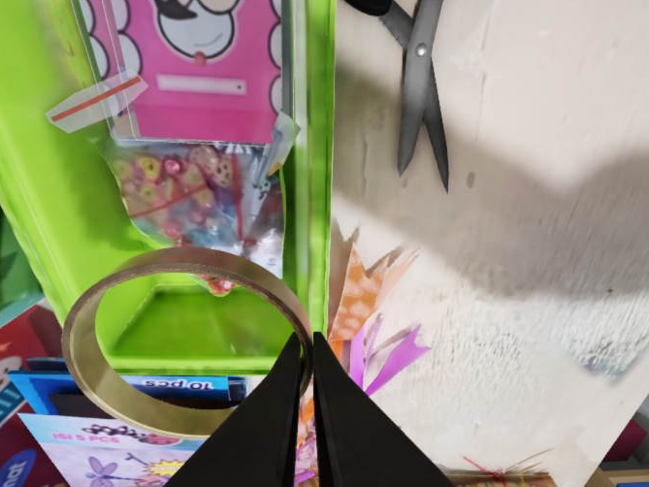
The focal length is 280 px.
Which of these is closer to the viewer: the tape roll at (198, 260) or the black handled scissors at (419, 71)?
tape roll
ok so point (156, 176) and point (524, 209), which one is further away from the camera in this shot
point (524, 209)
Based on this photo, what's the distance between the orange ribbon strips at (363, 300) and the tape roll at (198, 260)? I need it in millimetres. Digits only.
127
